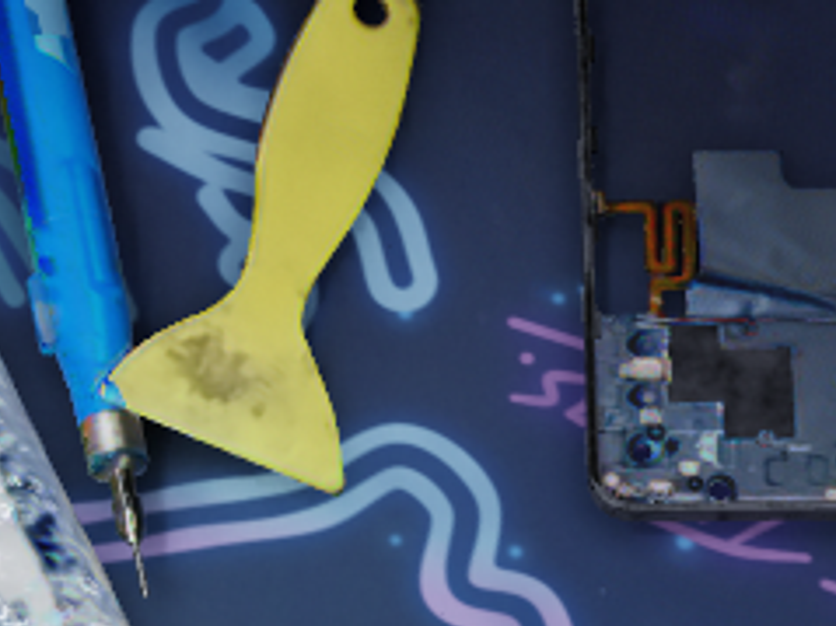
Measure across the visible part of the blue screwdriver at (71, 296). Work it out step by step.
Physical span ~ 2.1 cm
Endpoints: (31, 305), (125, 286)
Span in pixels = sqrt((125 - 31)**2 + (305 - 286)**2) = 96 px
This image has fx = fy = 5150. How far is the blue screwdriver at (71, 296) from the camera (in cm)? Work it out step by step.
Distance from the camera = focal length * physical span / span in pixels = 5150 * 2.1 / 96 = 112.7 cm
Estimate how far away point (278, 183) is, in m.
1.16
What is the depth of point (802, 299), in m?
1.16
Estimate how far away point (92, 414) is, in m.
1.13
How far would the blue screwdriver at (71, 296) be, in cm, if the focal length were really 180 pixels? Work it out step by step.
Distance from the camera = focal length * physical span / span in pixels = 180 * 2.1 / 96 = 3.9 cm
